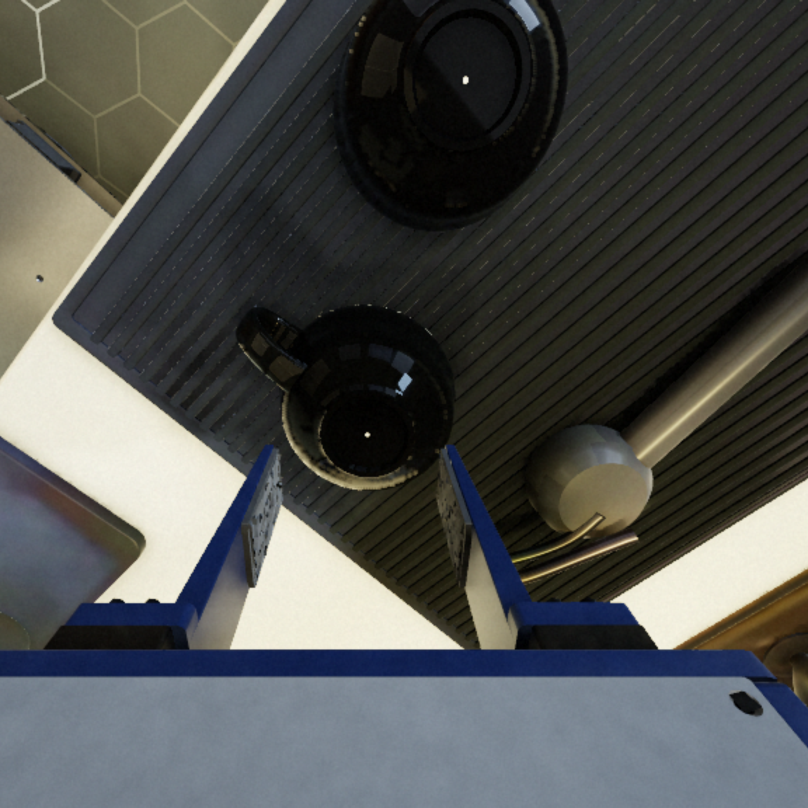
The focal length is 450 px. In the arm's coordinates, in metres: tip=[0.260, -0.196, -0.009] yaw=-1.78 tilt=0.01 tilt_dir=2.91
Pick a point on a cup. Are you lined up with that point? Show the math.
Cup: at (375, 424)
Going straight down, the gripper lands at: (360, 439)
Gap right in the image ≈ 0.008 m
Gap up in the image ≈ 0.008 m
Image right, in the arm's axes = (cos(yaw), sin(yaw)) = (cos(-1.78), sin(-1.78)) = (-0.208, -0.978)
Image up, in the arm's axes = (-sin(yaw), cos(yaw)) = (0.978, -0.208)
Move = gap right × image right + gap up × image up = 0.008 × (-0.208, -0.978) + 0.008 × (0.978, -0.208) = (0.006, -0.009) m
Goal = tip + move = (0.260, -0.196) + (0.006, -0.009) = (0.266, -0.205) m
Distance to move = √(0.006² + (-0.009)²) = 0.011 m
Lined up (within 0.02 m)? 0.011 < 0.02, so yes
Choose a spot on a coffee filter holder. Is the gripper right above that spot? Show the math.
Coffee filter holder: at (596, 462)
Going straight down, the gripper lands at: (360, 439)
Gap right in the image ≈ 0.136 m
Gap up in the image ≈ -0.031 m
Image right, in the arm's axes = (cos(yaw), sin(yaw)) = (cos(-1.78), sin(-1.78)) = (-0.208, -0.978)
Image up, in the arm's axes = (-sin(yaw), cos(yaw)) = (0.978, -0.208)
Move = gap right × image right + gap up × image up = 0.136 × (-0.208, -0.978) + (-0.031) × (0.978, -0.208) = (-0.059, -0.127) m
Goal = tip + move = (0.260, -0.196) + (-0.059, -0.127) = (0.201, -0.323) m
Distance to move = √((-0.059)² + (-0.127)²) = 0.140 m
Lined up (within 0.02 m)? 0.140 ≥ 0.02, so no
